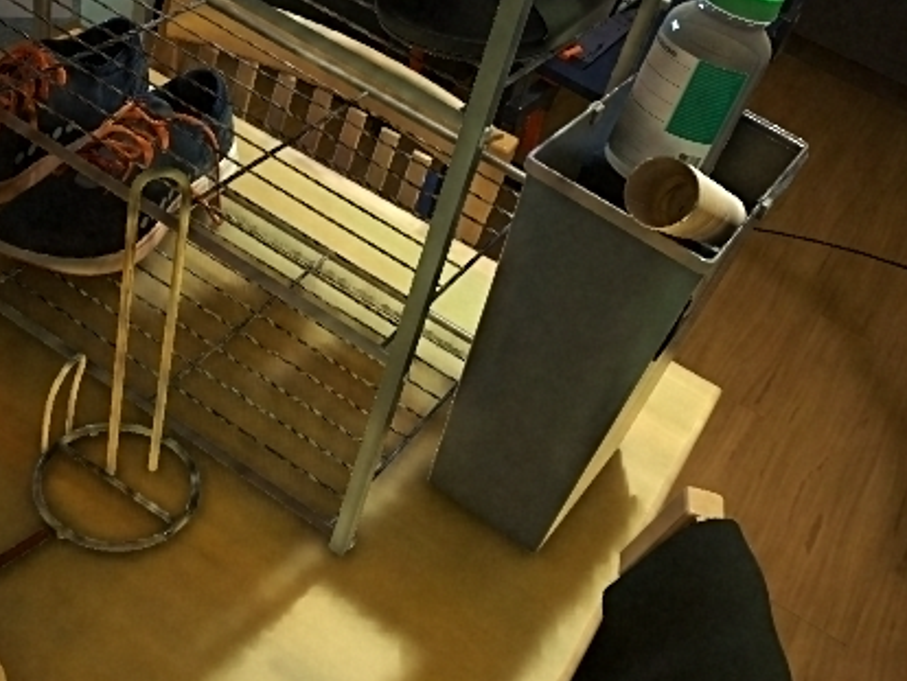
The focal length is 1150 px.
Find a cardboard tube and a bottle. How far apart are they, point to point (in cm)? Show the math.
Cardboard tube: pixel (660, 198), depth ≈ 79.6 cm
Bottle: pixel (715, 53), depth ≈ 81.5 cm
Offset across the image ≈ 11.3 cm
Depth offset = 81.5 − 79.6 = 1.9 cm
Distance = √(offset across the image² + depth offset²) = √(11.3² + 1.9²) = 11.5 cm
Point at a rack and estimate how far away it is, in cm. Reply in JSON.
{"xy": [119, 373], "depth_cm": 85.4}
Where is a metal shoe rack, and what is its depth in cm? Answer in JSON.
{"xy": [428, 274], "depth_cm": 73.9}
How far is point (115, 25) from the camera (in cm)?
118.6
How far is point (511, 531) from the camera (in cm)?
98.7
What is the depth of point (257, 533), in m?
0.936
